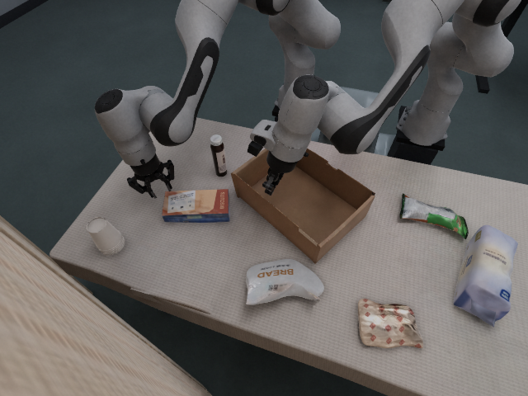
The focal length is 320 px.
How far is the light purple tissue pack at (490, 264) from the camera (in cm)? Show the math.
Real size ~ 24.0 cm
Edges: (478, 317), (498, 230)
Size in pixels = sqrt((498 - 478)**2 + (317 - 230)**2) = 89 px
Depth = focal length * real size / size in pixels = 320 * 24.0 / 89 = 86.3 cm
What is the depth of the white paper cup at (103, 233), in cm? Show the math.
Real size ~ 12.4 cm
Edges: (92, 219), (118, 252)
Size in pixels = sqrt((118 - 92)**2 + (252 - 219)**2) = 42 px
Depth = focal length * real size / size in pixels = 320 * 12.4 / 42 = 94.5 cm
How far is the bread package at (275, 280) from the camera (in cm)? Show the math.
Real size ~ 20.3 cm
Edges: (246, 283), (319, 278)
Size in pixels = sqrt((319 - 246)**2 + (283 - 278)**2) = 73 px
Depth = focal length * real size / size in pixels = 320 * 20.3 / 73 = 89.0 cm
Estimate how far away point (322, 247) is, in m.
0.82
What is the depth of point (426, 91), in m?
1.07
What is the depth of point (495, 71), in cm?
90.3
